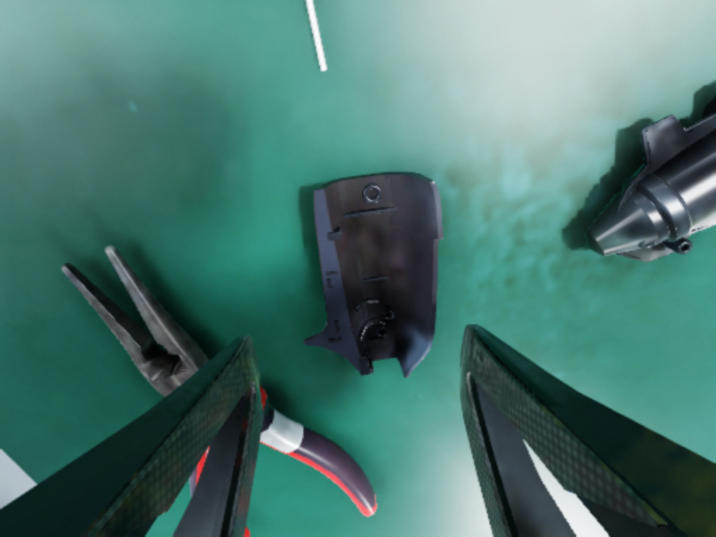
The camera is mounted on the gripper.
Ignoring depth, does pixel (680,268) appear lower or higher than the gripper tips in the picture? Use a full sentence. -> Pixel (680,268) is higher in the picture.
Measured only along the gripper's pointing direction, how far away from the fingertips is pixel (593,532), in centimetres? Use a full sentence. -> In the gripper's forward direction, the gap from the tips to pixel (593,532) measures 2.3 centimetres.
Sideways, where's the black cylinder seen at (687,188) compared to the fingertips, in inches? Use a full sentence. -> The left/right gap between the gripper fingers and the black cylinder seen at (687,188) measures 3.7 inches to the right.
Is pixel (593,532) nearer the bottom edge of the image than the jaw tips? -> Yes.
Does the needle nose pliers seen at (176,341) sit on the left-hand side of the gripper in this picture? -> yes
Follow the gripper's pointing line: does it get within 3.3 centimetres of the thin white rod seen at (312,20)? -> no
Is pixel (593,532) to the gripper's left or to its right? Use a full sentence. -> For alignment with pixel (593,532), the direction of travel is right.
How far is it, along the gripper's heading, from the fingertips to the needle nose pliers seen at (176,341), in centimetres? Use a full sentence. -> For the fingertips to be even with the needle nose pliers seen at (176,341), the arm must advance 2.4 centimetres.
